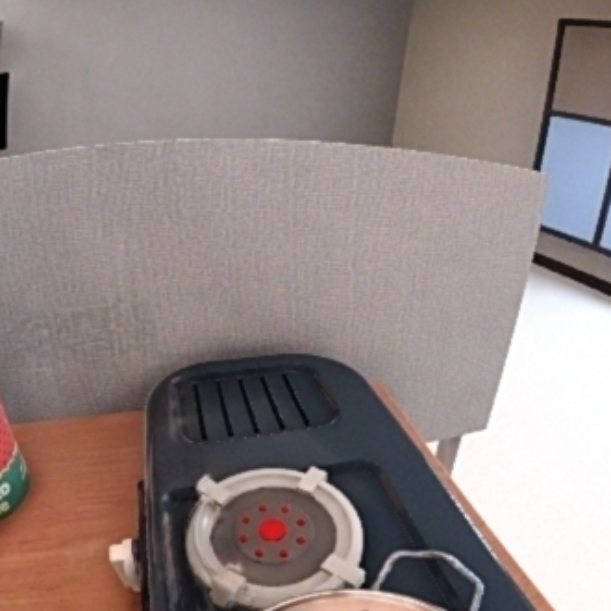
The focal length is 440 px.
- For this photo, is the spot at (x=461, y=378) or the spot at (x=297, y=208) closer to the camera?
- The spot at (x=297, y=208).
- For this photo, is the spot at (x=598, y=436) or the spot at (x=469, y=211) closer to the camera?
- The spot at (x=469, y=211).
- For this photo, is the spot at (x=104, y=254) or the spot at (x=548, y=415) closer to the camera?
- The spot at (x=104, y=254).
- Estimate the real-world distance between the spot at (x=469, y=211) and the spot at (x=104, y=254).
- 28.9 cm.
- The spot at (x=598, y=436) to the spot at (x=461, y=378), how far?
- 129.8 cm.
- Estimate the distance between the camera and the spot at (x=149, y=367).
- 33.3 cm.
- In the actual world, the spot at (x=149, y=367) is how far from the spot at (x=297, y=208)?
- 16.6 cm.
